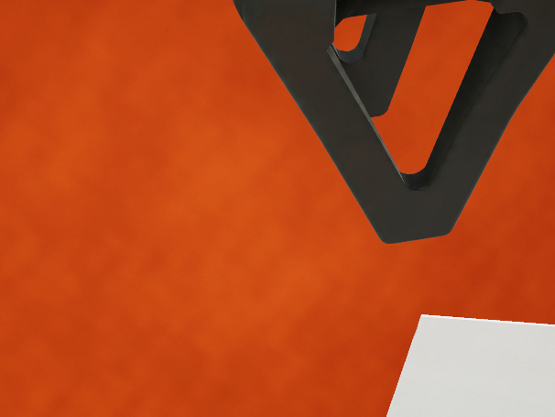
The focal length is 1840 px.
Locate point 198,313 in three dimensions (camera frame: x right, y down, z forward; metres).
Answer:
(-0.024, 0.032, 0.556)

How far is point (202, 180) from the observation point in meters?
0.537

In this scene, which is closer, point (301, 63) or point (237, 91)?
point (301, 63)

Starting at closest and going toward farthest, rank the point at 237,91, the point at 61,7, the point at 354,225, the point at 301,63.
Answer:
the point at 301,63
the point at 61,7
the point at 237,91
the point at 354,225

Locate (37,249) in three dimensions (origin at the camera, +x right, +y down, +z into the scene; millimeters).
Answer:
(-69, 12, 524)

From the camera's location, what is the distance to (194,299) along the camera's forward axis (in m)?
0.553

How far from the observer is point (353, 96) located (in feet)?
1.107

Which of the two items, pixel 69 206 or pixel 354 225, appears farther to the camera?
pixel 354 225

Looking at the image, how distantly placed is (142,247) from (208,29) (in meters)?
0.068

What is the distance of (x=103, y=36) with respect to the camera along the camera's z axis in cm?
50.5

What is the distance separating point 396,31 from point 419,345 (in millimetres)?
128

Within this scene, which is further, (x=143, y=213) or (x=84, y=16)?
(x=143, y=213)

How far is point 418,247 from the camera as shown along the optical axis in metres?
0.580

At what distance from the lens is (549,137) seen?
22.95 inches

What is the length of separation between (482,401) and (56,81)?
14.7cm

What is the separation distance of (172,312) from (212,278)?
1.6cm

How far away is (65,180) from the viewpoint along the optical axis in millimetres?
519

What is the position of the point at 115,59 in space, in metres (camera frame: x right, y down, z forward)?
(-0.045, -0.041, 0.510)

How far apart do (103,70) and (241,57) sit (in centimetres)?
4.2

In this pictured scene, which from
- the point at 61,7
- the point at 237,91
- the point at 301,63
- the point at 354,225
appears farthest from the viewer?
the point at 354,225

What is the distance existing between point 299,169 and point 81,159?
0.069 m

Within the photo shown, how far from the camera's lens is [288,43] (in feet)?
1.050

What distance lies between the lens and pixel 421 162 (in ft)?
1.859
